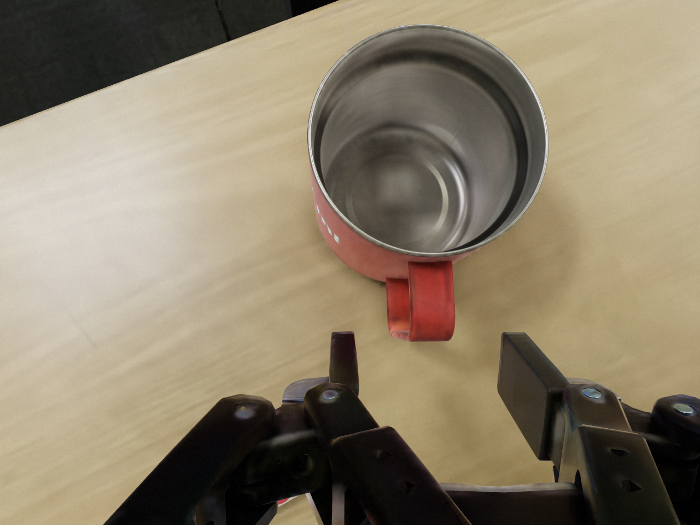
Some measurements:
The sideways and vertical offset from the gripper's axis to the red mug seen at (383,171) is 0.4 cm to the left and 4.9 cm up.
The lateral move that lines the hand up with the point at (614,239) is 12.0 cm to the right.
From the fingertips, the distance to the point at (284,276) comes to 11.5 cm.
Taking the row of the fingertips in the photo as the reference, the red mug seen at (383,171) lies above it.
